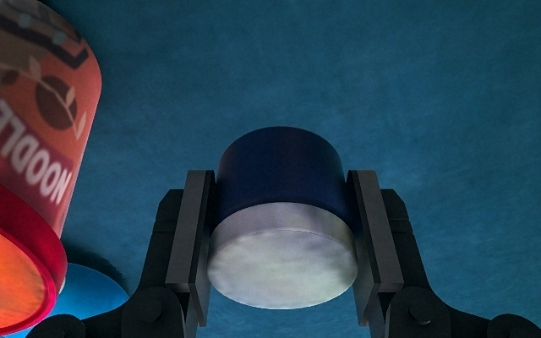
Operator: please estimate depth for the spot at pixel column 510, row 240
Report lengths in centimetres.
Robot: 33.7 centimetres
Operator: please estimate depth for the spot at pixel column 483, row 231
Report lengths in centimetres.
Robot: 32.9 centimetres
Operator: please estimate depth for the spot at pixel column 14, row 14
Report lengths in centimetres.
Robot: 18.2 centimetres
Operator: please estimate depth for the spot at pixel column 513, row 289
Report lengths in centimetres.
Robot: 39.3 centimetres
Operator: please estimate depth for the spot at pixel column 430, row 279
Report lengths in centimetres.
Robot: 38.0 centimetres
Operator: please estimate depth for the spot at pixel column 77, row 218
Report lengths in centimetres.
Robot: 31.8 centimetres
